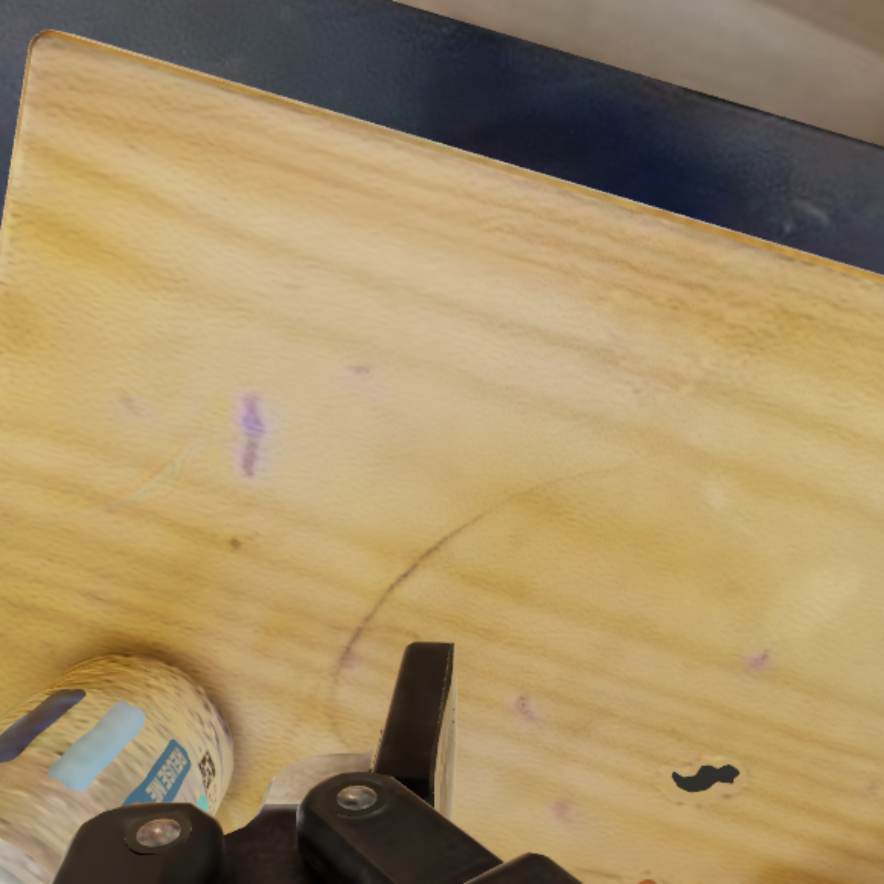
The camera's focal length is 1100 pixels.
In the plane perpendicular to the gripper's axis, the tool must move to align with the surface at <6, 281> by 7.5 in left and 1.5 in up.
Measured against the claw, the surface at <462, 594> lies left.
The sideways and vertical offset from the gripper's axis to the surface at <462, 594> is 2.1 in left and 2.3 in down.
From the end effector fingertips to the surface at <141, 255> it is 9.2 in.
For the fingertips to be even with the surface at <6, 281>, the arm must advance 7.0 in.
